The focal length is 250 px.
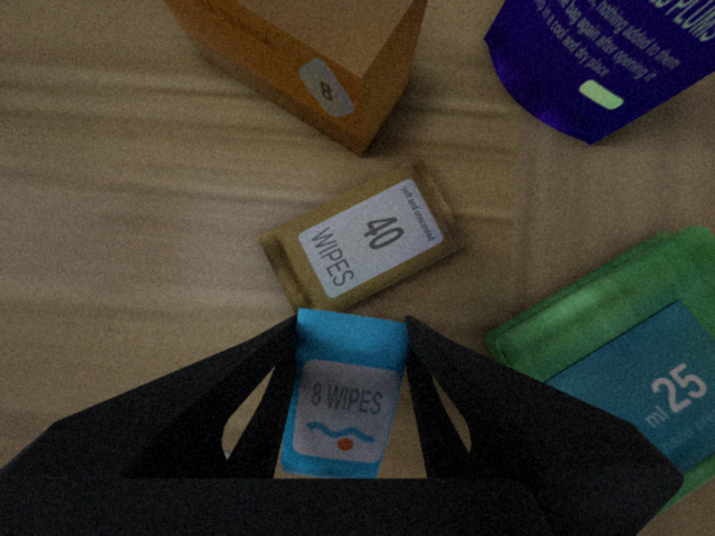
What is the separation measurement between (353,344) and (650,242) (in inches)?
9.30

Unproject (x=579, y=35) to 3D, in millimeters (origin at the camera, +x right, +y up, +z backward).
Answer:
(138, 145, -154)

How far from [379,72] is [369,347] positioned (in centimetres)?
14.3

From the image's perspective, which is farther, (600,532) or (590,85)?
(590,85)

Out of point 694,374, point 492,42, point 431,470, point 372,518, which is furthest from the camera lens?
point 492,42

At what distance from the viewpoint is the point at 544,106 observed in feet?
0.622

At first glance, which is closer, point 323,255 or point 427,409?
point 427,409

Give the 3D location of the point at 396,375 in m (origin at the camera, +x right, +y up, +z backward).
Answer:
(0.016, -0.045, -0.103)

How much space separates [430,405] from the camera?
0.283ft

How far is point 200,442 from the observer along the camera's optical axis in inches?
1.76

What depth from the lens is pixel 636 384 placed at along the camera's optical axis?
0.510 feet

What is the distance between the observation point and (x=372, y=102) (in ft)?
0.497

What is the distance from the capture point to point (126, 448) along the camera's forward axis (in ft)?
0.110

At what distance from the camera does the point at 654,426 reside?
0.504ft

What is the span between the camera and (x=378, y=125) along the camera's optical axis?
191 millimetres

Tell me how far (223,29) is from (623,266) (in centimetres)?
29.7

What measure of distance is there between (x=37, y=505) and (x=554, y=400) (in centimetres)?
7.4
